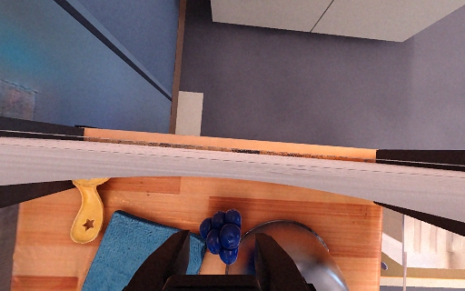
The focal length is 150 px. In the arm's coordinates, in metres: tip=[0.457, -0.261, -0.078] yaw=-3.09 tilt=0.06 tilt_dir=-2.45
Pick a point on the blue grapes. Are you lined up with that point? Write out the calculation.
Blue grapes: pixel (227, 243)
Going straight down, the gripper lands at: (222, 237)
Offset right in the image ≈ 0.004 m
Offset up in the image ≈ -0.003 m
Image right, in the arm's axes = (cos(yaw), sin(yaw)) = (cos(-3.09), sin(-3.09)) = (-0.999, -0.052)
Image up, in the arm's axes = (-sin(yaw), cos(yaw)) = (0.052, -0.999)
Move = offset right × image right + offset up × image up = 0.004 × (-0.999, -0.052) + (-0.003) × (0.052, -0.999) = (-0.004, 0.003) m
New position = tip + move = (0.457, -0.261) + (-0.004, 0.003) = (0.453, -0.258) m
Distance to move = √((-0.004)² + 0.003²) = 0.005 m
Lined up (within 0.02 m)? 0.005 < 0.02, so yes
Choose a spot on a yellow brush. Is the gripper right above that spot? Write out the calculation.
Yellow brush: pixel (85, 235)
Going straight down, the gripper lands at: (222, 237)
Offset right in the image ≈ -0.138 m
Offset up in the image ≈ -0.016 m
Image right, in the arm's axes = (cos(yaw), sin(yaw)) = (cos(-3.09), sin(-3.09)) = (-0.999, -0.052)
Image up, in the arm's axes = (-sin(yaw), cos(yaw)) = (0.052, -0.999)
Move = offset right × image right + offset up × image up = -0.138 × (-0.999, -0.052) + (-0.016) × (0.052, -0.999) = (0.137, 0.023) m
New position = tip + move = (0.457, -0.261) + (0.137, 0.023) = (0.594, -0.238) m
Distance to move = √(0.137² + 0.023²) = 0.139 m
Lined up (within 0.02 m)? 0.139 ≥ 0.02, so no
